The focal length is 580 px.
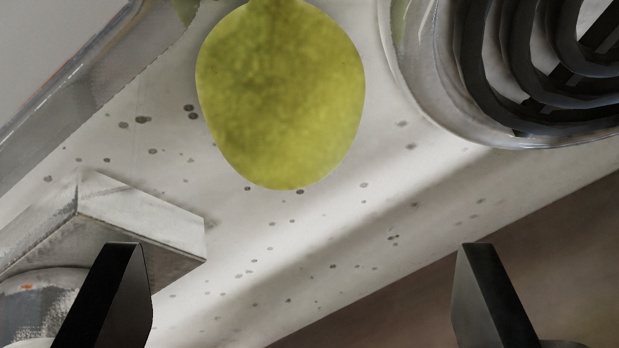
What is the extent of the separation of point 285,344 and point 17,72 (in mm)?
202

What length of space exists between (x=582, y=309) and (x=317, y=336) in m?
0.13

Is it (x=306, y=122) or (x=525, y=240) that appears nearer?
(x=306, y=122)

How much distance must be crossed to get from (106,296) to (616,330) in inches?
7.39

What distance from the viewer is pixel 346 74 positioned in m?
0.12

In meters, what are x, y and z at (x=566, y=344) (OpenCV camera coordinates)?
(0.043, 0.029, 0.098)

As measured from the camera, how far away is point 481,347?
0.11 meters

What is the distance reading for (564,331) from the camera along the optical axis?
0.22 m

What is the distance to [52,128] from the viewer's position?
15.9 centimetres

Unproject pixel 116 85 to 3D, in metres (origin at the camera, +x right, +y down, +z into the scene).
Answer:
(-0.051, -0.023, 0.152)

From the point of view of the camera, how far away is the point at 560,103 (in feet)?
0.54

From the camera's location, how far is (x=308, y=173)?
133 millimetres

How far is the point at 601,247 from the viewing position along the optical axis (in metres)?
0.23

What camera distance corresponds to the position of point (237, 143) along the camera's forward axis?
0.12 metres

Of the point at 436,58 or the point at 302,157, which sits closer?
the point at 302,157

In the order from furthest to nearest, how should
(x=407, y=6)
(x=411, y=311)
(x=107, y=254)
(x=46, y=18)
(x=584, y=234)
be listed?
(x=411, y=311) > (x=584, y=234) > (x=46, y=18) > (x=407, y=6) > (x=107, y=254)

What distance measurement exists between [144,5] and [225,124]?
0.04m
